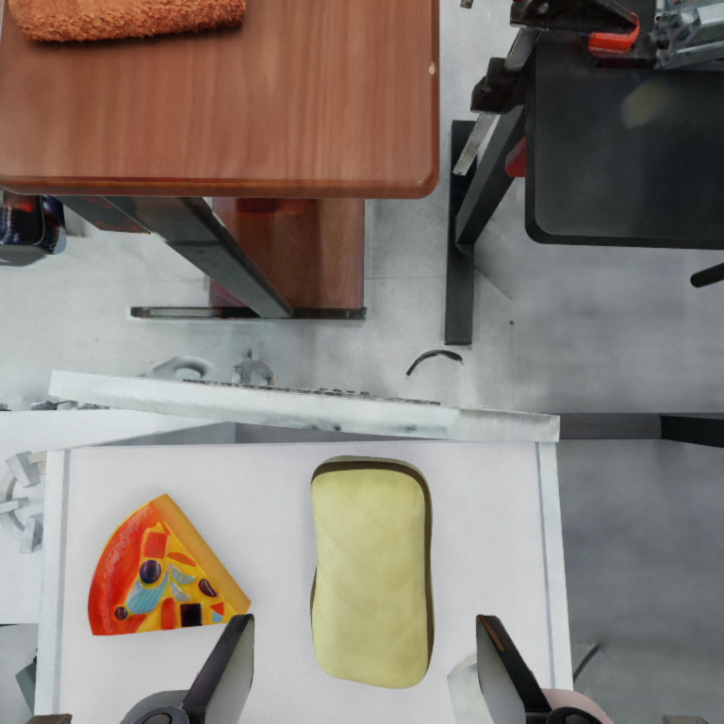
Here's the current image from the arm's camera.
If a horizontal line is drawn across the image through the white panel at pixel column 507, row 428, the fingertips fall below it.
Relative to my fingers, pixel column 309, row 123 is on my left.
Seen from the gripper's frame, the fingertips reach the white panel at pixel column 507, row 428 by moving 6 centimeters right, 6 centimeters up and 4 centimeters forward.
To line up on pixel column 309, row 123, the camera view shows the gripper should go up.
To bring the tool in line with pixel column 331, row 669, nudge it left.
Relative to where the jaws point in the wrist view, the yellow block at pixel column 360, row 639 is 1 centimeter down.
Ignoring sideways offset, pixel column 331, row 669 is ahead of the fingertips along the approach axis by 2 centimeters.
